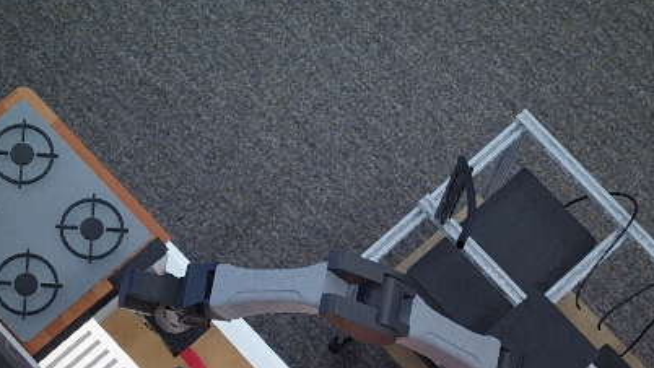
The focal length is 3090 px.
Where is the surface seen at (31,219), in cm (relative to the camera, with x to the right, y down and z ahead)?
(-42.0, 5.0, 439.5)

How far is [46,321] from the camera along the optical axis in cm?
434.9

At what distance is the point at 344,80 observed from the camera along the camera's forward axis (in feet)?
16.68

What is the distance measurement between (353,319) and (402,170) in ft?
3.40

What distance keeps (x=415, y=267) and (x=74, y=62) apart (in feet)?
2.68

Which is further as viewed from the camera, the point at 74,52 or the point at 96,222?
the point at 74,52

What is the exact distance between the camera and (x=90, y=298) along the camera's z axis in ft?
14.34

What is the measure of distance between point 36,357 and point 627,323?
3.656 ft

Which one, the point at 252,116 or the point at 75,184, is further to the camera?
the point at 252,116

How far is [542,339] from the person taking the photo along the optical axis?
14.497 ft

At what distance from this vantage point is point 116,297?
4.39 meters

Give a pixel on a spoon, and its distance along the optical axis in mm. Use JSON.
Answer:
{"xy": [189, 357], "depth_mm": 4404}

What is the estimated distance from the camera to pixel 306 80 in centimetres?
507.8

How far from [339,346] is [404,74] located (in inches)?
19.92

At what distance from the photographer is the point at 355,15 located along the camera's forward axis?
512.4cm

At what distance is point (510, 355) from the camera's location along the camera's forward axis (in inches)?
167.39

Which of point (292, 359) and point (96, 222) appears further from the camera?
point (292, 359)

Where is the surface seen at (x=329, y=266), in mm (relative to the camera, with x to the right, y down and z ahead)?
(3, 108, 4045)
